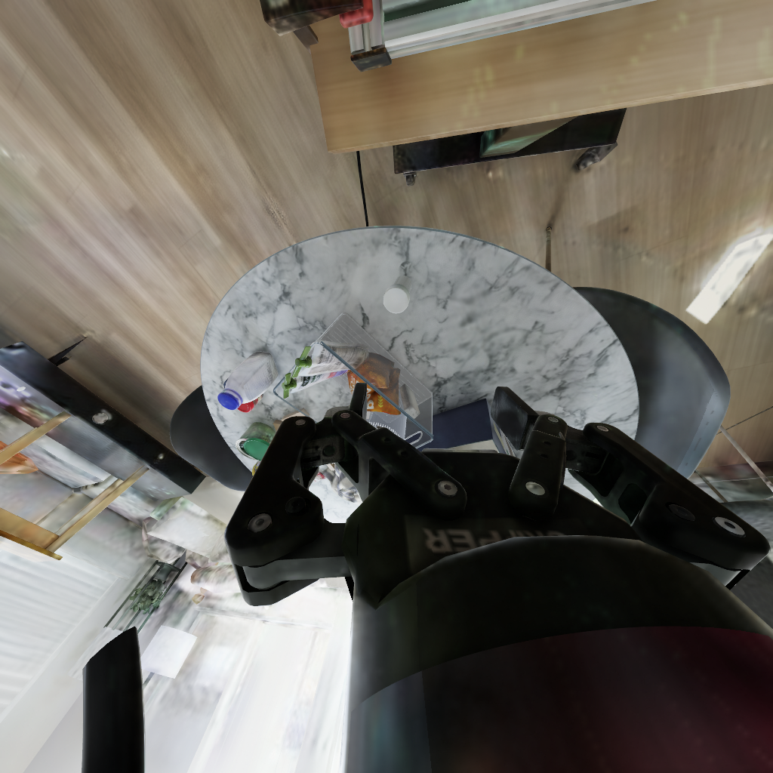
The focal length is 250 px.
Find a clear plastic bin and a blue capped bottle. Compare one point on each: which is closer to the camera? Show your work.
Clear plastic bin: at (390, 388), depth ≈ 42.8 cm
Blue capped bottle: at (248, 371), depth ≈ 48.6 cm
Comparison: 42.8 < 48.6
Closer to the camera: clear plastic bin
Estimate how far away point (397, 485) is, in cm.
8.1
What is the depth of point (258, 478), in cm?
7.8
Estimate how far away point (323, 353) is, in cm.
39.2
